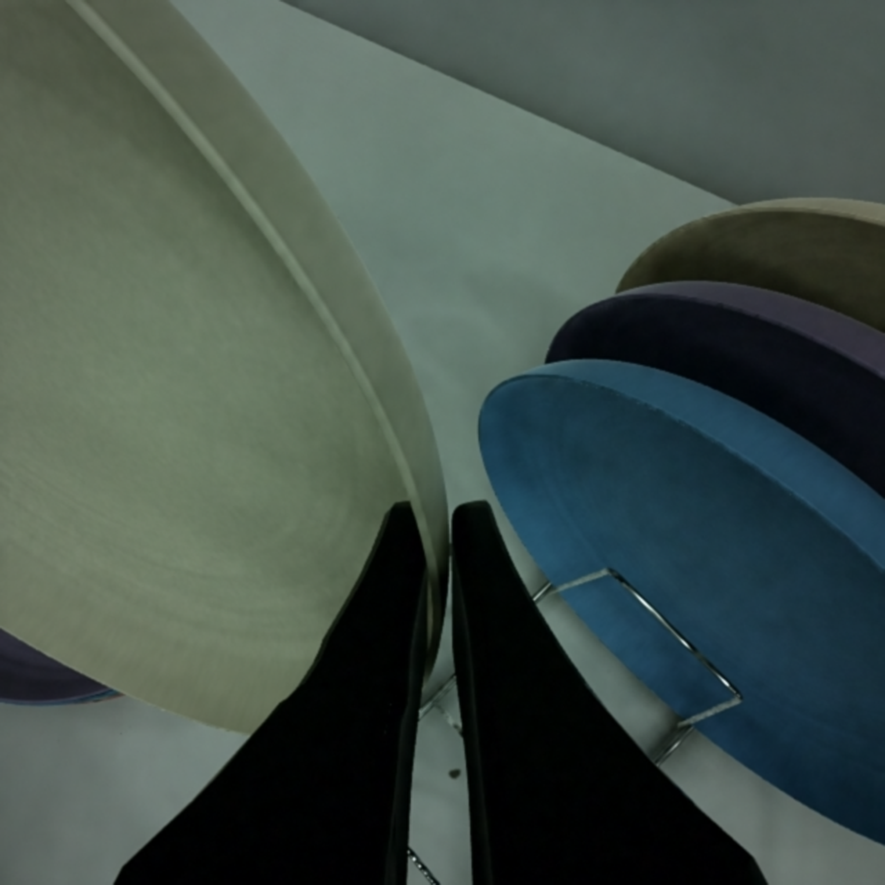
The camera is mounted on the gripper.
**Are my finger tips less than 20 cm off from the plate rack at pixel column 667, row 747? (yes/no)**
no

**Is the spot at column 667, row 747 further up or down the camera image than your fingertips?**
down

